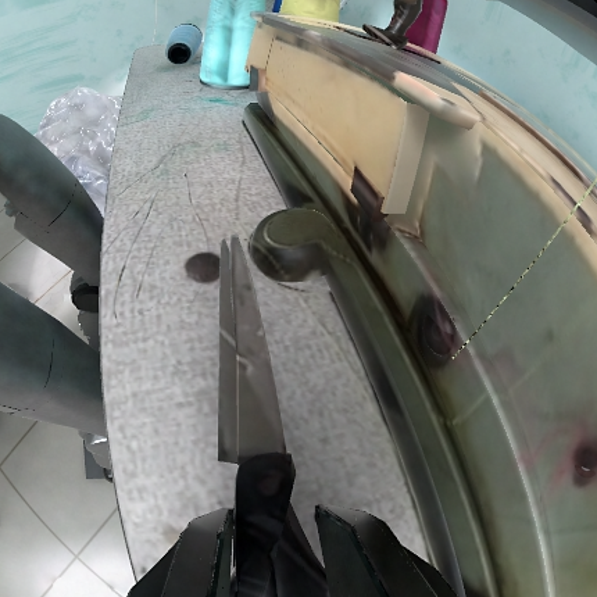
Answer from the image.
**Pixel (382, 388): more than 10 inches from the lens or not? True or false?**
false

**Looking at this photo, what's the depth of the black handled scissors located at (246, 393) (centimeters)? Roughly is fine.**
roughly 9 centimeters

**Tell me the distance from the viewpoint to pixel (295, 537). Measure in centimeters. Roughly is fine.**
roughly 7 centimeters

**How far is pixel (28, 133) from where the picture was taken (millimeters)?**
roughly 251 millimeters

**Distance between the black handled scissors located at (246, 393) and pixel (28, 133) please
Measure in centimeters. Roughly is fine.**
roughly 42 centimeters

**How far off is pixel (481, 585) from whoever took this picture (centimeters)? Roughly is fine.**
roughly 7 centimeters

